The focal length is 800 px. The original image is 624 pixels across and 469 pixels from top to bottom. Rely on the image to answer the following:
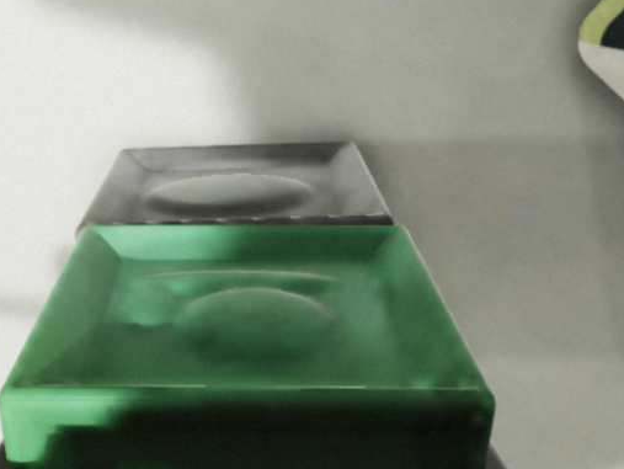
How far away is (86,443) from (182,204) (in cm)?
7.0

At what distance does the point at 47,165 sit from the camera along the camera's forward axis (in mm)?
182

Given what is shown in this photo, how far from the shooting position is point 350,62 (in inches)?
7.10

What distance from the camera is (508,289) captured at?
20.3 cm

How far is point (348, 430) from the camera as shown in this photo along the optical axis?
8.8 cm

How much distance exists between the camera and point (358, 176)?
160mm

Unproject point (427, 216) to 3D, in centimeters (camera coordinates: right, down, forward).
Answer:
(2.7, -0.4, 19.4)

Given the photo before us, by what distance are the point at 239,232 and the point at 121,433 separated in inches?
1.93

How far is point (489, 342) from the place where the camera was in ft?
0.68

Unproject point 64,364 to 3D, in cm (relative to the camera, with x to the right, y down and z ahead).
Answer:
(-2.9, 1.5, 9.1)

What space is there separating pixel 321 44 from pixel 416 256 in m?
0.07

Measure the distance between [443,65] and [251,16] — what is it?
1.70 inches

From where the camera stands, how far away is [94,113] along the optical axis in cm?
17.9

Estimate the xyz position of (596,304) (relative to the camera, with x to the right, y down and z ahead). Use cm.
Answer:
(7.1, 1.8, 20.6)

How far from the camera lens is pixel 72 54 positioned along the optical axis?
0.17 meters

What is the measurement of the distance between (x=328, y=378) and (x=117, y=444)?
1.01 inches

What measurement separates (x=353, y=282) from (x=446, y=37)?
0.266 feet

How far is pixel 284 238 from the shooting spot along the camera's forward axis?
12.9cm
